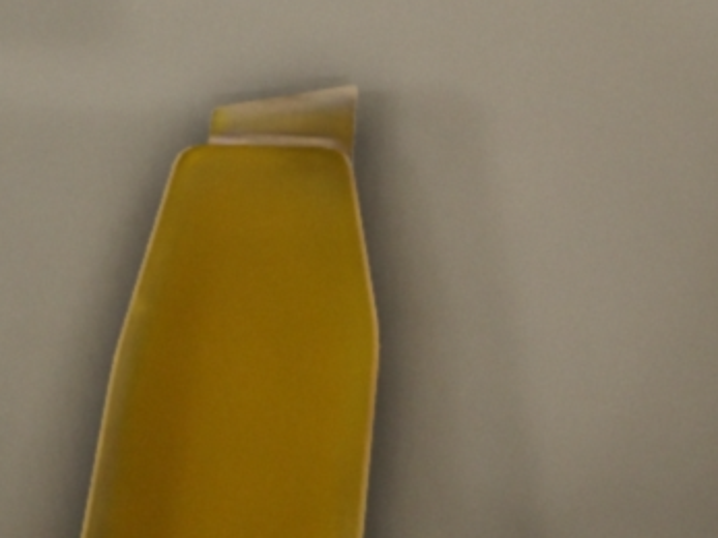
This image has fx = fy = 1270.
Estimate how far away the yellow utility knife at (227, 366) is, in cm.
15.4
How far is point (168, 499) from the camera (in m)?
0.148
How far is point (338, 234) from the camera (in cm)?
16.2
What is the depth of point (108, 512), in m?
0.147
